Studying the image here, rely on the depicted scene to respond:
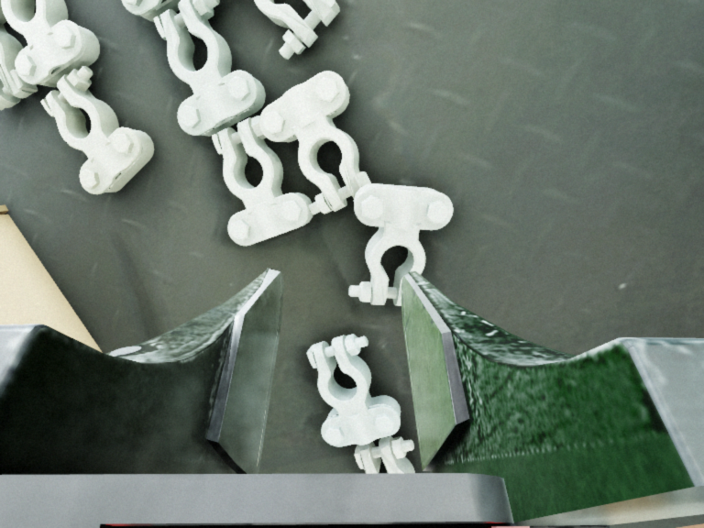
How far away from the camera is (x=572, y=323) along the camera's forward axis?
0.208m

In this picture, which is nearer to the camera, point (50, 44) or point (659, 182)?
point (659, 182)

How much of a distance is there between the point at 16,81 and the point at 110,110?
54 mm

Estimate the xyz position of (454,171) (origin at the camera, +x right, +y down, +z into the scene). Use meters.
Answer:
(0.051, -0.046, 0.204)

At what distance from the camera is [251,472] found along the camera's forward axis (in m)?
0.109

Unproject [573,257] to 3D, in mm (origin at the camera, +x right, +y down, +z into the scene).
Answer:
(109, -3, 201)

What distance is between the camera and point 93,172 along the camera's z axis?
0.748 ft

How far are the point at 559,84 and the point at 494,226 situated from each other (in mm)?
70

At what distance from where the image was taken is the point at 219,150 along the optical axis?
0.214 meters

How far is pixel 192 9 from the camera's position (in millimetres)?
199

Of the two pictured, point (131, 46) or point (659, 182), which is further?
point (131, 46)

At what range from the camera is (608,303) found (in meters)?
0.203

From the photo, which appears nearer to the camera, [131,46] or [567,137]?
[567,137]

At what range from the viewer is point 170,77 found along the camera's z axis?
0.738 feet

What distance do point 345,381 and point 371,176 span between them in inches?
4.75

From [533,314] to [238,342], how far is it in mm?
170

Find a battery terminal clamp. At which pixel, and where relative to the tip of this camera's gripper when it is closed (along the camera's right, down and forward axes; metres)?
[114,170], offset (-0.127, -0.053, 0.080)

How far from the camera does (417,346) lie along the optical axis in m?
0.122
